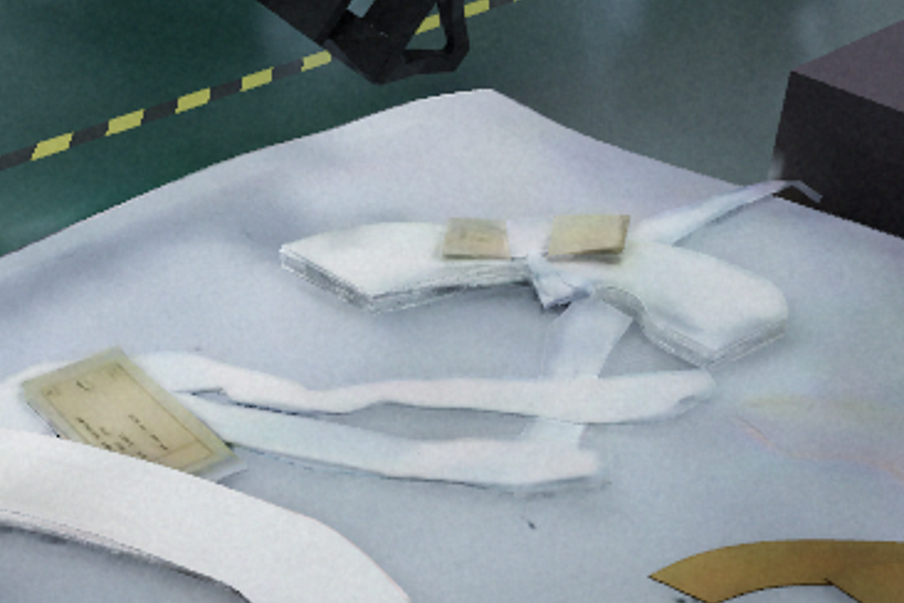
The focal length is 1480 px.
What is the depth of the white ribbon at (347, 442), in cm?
65.7
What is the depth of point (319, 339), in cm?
72.7
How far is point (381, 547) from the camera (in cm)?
60.6
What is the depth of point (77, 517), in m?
0.600
